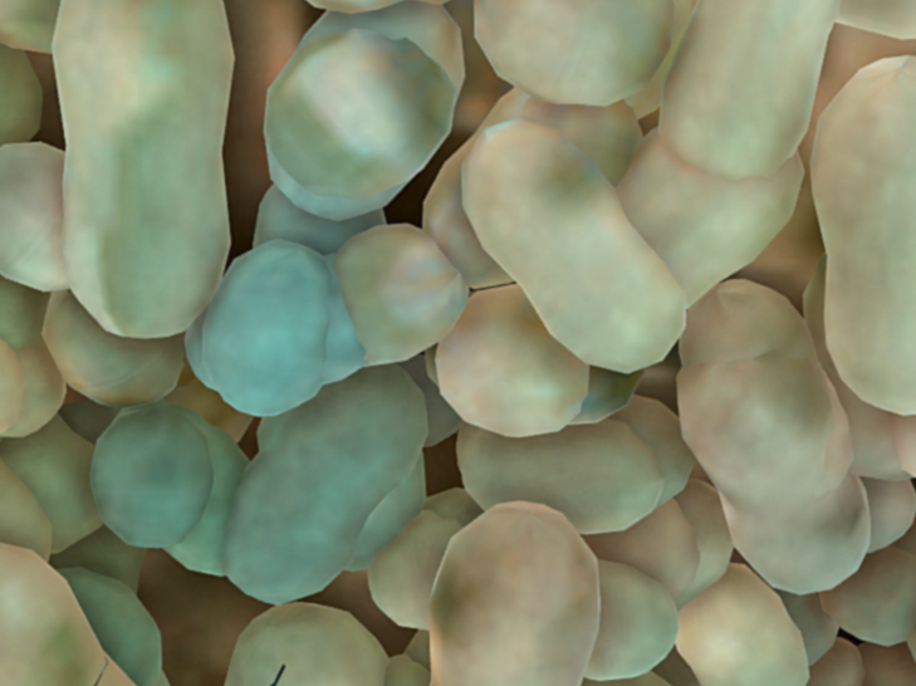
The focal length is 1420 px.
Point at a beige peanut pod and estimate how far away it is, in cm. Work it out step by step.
Pixel: (532, 647)
Edges: (429, 603), (599, 627)
Size in the image = √((599 - 429)² + (627 - 603)²) = 172 px
Actual size ≈ 1.4 cm
Distance from the camera = focal length · actual size / size in the image = 1420 · 1.4 / 172 = 11.6 cm
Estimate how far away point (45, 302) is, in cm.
12.4
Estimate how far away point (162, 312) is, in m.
0.115
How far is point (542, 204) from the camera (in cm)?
10.9
